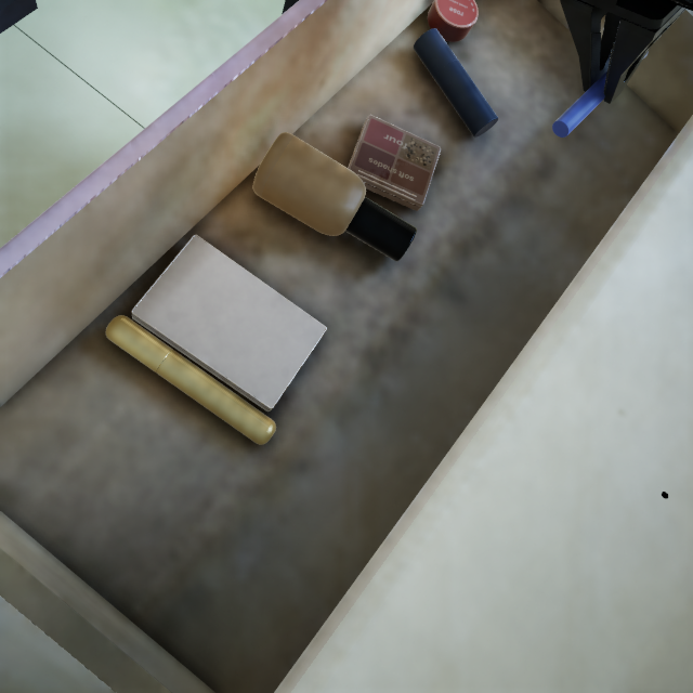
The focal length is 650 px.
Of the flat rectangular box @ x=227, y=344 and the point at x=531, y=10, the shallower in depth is the flat rectangular box @ x=227, y=344.
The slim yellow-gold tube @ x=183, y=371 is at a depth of 15.2 in.
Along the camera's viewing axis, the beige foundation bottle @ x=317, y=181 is 16.3 in out.
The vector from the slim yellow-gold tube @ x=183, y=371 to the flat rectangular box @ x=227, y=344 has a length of 1.3 in.
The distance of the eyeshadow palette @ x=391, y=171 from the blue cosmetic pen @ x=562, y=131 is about 4.7 in.
